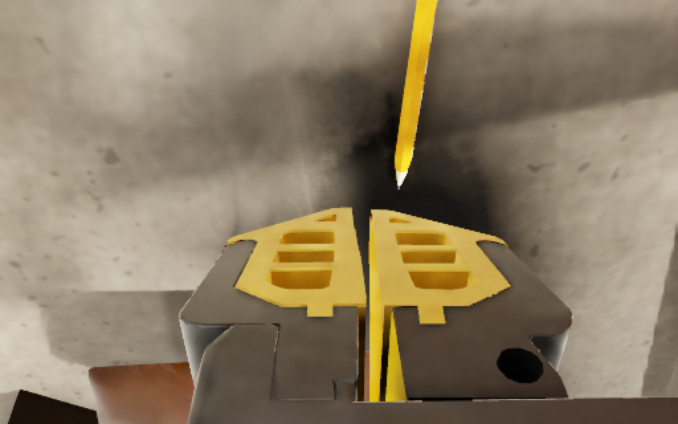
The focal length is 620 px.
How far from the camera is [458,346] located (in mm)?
82

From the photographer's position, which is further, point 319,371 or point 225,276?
point 225,276

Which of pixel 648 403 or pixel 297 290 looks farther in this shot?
pixel 297 290

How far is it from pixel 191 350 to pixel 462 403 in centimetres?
3.9

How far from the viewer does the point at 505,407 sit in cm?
6.8

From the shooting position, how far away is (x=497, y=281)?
9.8 cm

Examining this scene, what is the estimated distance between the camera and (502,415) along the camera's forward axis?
68 mm

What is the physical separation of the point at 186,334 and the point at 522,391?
46 mm

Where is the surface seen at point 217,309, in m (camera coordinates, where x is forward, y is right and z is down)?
(0.088, -0.017, 0.014)

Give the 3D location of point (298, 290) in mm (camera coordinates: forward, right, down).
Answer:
(95, -6, 12)

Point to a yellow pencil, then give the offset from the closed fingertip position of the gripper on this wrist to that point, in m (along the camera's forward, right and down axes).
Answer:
(411, 122), offset (0.091, 0.023, -0.041)

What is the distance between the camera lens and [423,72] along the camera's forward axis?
23.1 cm

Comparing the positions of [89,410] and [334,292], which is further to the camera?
[89,410]

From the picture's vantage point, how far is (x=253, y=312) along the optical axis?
0.087 m

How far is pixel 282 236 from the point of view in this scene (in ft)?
0.408

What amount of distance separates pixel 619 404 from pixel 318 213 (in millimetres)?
83

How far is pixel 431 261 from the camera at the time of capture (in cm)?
11.6
